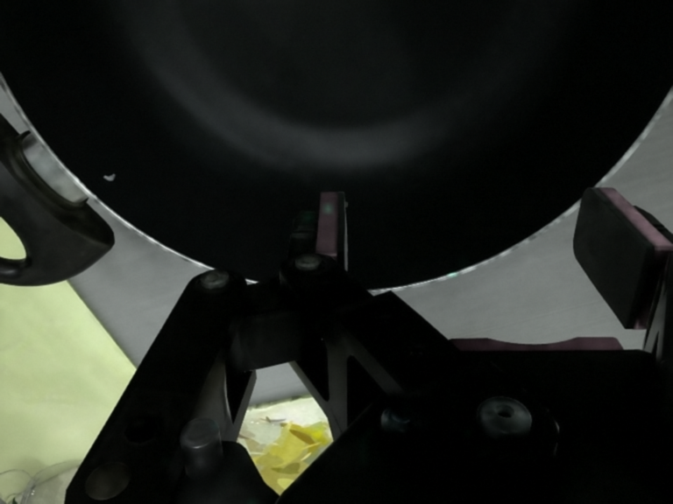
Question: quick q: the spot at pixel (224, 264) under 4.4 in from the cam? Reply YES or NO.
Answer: NO

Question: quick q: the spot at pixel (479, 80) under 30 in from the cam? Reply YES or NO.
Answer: YES

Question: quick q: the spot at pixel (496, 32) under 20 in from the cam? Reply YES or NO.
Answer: YES

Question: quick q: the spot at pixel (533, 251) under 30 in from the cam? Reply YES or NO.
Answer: YES

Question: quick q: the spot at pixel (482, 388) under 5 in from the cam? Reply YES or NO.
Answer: YES

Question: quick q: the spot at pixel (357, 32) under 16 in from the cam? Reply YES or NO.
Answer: YES

